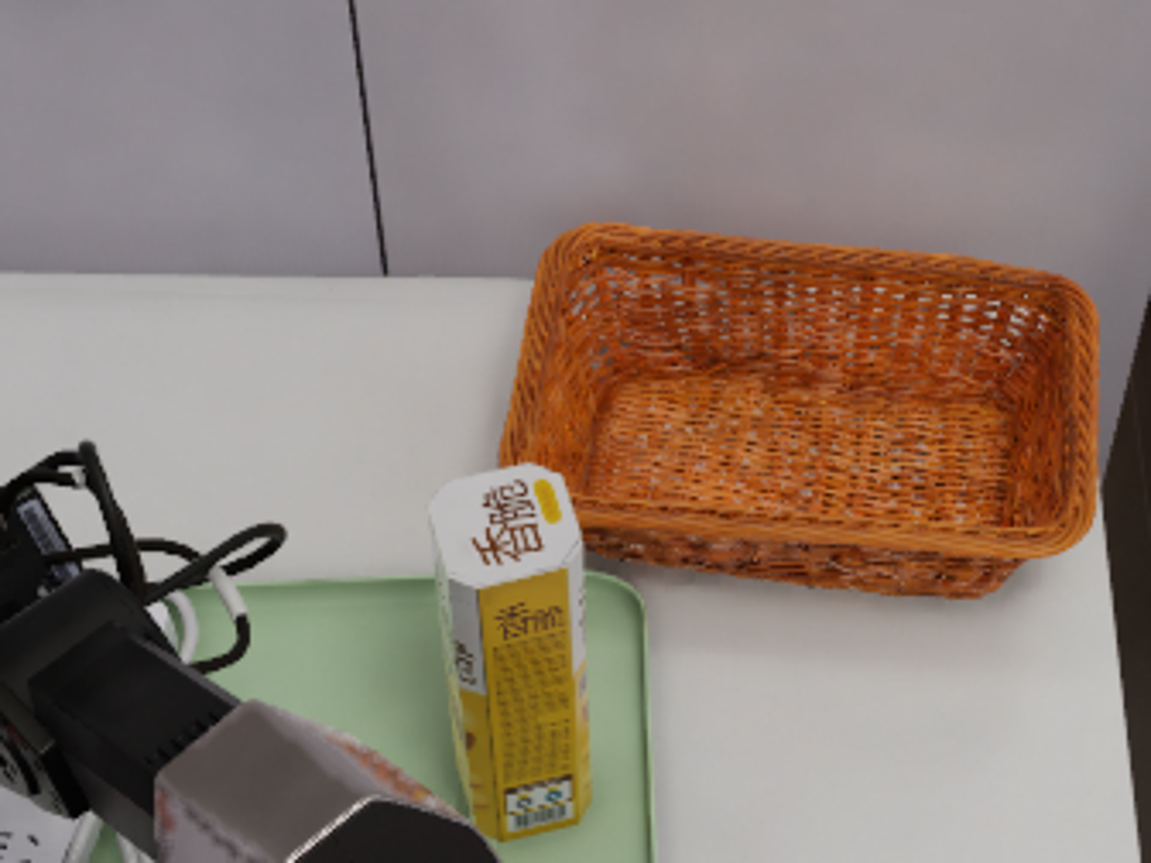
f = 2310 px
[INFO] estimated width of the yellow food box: 6.2 centimeters
